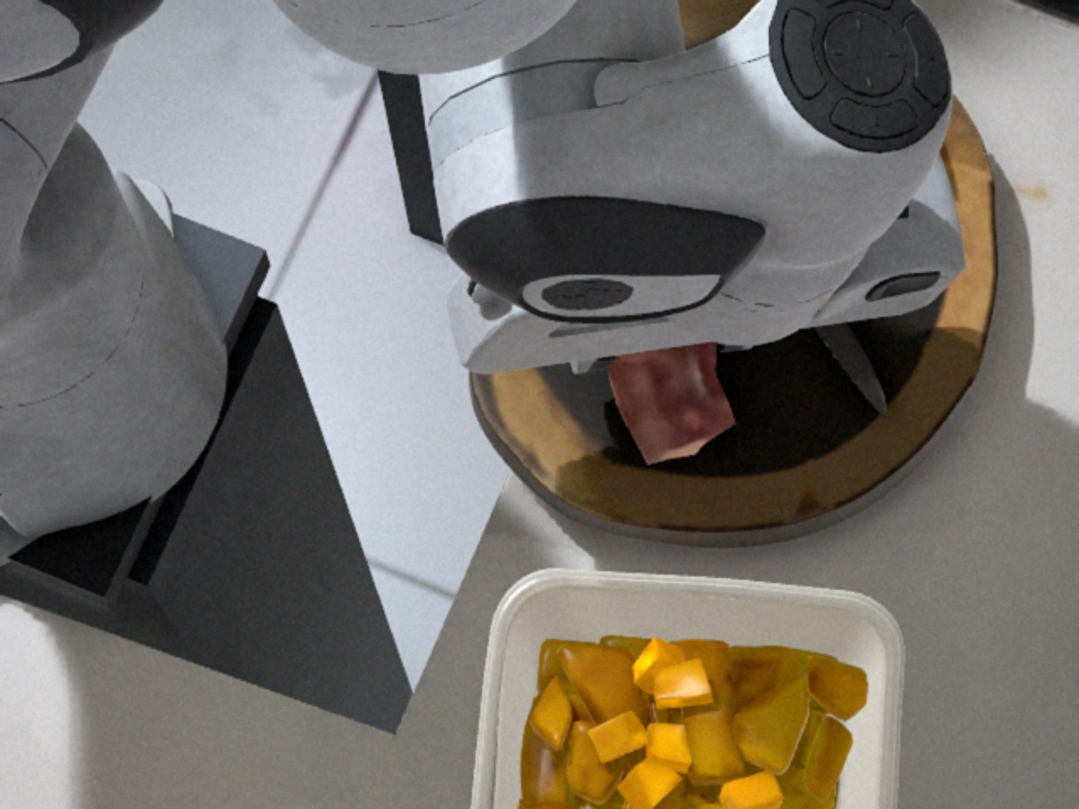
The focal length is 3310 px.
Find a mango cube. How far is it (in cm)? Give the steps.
Location: (660, 777)
Edges: (629, 802), (666, 765)
Span in the image = √((666 - 629)² + (802 - 765)²) = 52 px
Real span ≈ 2.2 cm
Depth = focal length · real span / span in the image = 3310 · 2.2 / 52 = 140.0 cm
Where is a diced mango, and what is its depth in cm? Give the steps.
Location: (713, 737)
Edges: (707, 704), (717, 783)
Span in the image = √((717 - 707)² + (783 - 704)²) = 80 px
Real span ≈ 3.3 cm
Depth = focal length · real span / span in the image = 3310 · 3.3 / 80 = 136.5 cm
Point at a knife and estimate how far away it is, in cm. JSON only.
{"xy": [843, 339], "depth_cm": 141.8}
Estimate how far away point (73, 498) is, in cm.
140.6
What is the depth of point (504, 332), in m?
1.278
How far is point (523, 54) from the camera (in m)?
1.137
